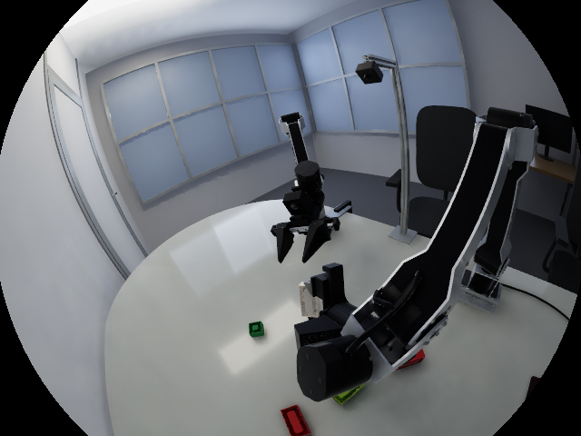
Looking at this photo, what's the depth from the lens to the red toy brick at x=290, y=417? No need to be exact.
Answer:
~23 centimeters
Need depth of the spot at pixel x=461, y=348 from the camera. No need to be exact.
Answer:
~25 centimeters
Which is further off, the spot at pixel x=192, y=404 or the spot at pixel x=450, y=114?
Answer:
The spot at pixel x=450, y=114
